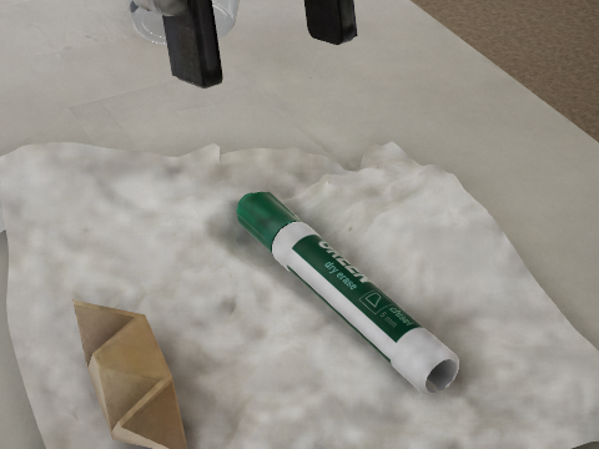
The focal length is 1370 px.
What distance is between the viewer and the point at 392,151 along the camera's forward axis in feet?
1.910

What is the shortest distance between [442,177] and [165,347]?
0.134 metres

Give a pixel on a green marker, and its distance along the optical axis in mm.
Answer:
[326,277], 501 mm

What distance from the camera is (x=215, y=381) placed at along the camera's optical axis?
0.471 m

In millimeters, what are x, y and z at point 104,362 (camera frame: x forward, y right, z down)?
(448, -64, 45)

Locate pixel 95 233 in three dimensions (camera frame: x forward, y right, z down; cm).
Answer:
(52.9, -7.9, 0.4)

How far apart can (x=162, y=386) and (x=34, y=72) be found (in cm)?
25.4

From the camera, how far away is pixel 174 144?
60.1 centimetres

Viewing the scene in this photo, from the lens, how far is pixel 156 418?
43.6 centimetres

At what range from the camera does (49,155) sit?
1.806 ft

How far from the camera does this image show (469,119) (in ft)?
2.048

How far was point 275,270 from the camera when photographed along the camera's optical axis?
52.5 centimetres

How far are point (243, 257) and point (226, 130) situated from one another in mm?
103

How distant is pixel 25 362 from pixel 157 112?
17.5 centimetres

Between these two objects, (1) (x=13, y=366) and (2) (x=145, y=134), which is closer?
(1) (x=13, y=366)

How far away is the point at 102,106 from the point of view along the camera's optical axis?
24.58 inches

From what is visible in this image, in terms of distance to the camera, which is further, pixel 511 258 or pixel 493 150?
pixel 493 150

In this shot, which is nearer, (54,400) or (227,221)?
(54,400)
